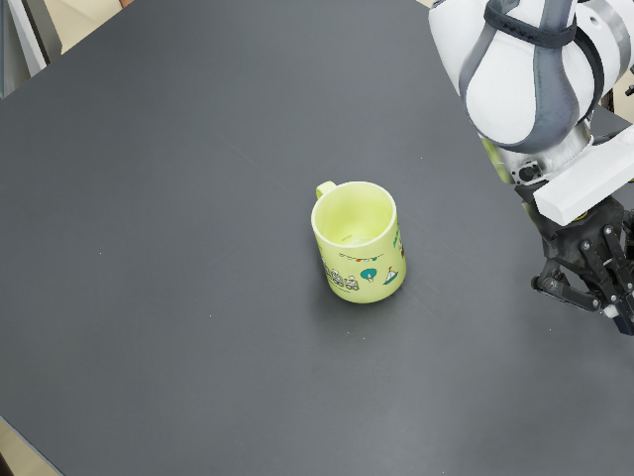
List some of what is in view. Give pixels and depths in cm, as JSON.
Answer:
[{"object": "yellow green mug", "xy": [363, 277], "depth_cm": 162.3}]

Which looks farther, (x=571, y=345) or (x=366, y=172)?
(x=366, y=172)

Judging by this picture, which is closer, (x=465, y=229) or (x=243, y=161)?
(x=465, y=229)

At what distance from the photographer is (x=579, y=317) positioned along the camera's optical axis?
63.18 inches

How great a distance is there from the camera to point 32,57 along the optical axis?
258.6 cm

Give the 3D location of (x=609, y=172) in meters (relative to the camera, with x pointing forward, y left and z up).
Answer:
(1.333, -0.242, 0.054)

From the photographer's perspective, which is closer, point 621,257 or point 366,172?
point 621,257

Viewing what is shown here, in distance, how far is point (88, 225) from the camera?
5.875ft

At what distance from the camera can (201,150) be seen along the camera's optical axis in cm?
183.4

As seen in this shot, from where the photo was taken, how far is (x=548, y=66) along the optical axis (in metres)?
1.219

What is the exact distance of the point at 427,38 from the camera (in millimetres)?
1886

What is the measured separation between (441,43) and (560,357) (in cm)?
37.4

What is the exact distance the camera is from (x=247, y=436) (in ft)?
5.193

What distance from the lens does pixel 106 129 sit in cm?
188.0

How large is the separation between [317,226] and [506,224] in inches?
8.22

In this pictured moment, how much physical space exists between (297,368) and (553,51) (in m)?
0.530

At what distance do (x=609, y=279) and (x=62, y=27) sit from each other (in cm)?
190.4

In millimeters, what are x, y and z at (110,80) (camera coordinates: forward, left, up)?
(1929, 247, 187)
